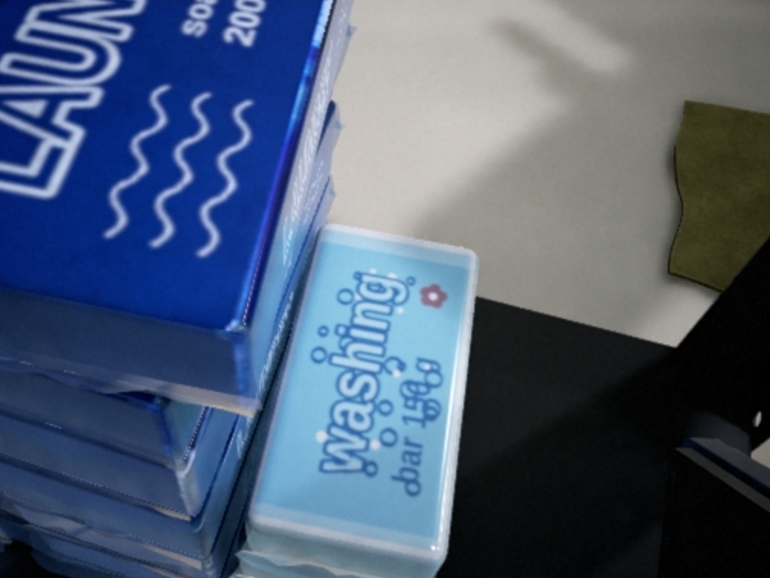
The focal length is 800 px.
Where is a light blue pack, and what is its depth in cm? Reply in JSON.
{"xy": [380, 533], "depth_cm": 19.5}
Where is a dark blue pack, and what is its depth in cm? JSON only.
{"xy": [153, 92], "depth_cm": 13.9}
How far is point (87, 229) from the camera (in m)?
0.12
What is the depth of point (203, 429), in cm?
16.5
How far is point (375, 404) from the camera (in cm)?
21.4
